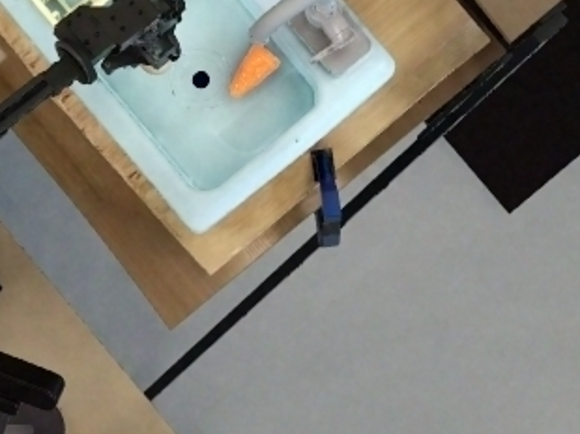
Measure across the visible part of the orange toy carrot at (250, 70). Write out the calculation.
True size: about 5.7 cm
Edge pixels: (230, 91), (269, 52)
Size in the image = sqrt((269 - 230)^2 + (91 - 52)^2) = 55 px
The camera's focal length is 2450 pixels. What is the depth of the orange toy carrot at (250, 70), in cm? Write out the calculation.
Distance from the camera = focal length * true size / size in the image = 2450 * 5.7 / 55 = 253.9 cm
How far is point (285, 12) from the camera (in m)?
2.26
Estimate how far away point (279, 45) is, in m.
2.49
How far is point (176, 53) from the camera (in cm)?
229.4
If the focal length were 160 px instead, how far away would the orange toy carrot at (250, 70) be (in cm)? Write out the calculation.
Distance from the camera = focal length * true size / size in the image = 160 * 5.7 / 55 = 16.6 cm
